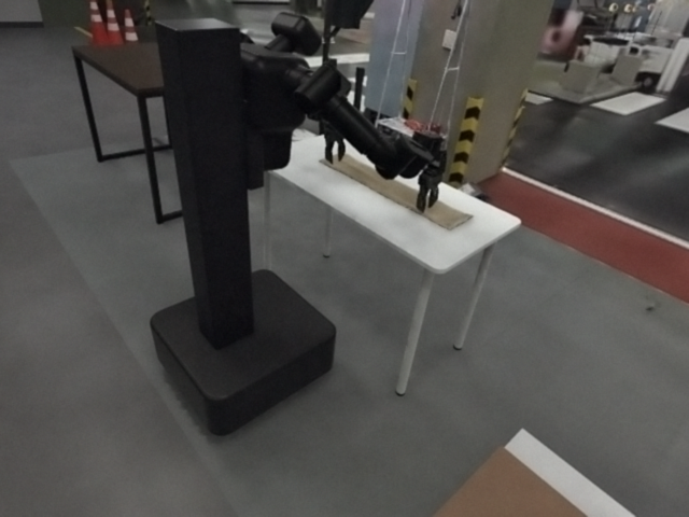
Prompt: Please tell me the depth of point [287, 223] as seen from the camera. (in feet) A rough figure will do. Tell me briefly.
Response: 11 ft.

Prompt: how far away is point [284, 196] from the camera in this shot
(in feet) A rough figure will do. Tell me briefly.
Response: That's 12 ft.

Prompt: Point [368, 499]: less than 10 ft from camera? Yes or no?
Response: Yes

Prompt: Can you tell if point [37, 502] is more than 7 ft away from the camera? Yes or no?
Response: No

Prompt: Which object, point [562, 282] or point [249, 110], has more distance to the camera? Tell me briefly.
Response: Point [562, 282], by depth.

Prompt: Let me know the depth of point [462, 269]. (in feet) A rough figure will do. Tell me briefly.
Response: 10 ft or so.

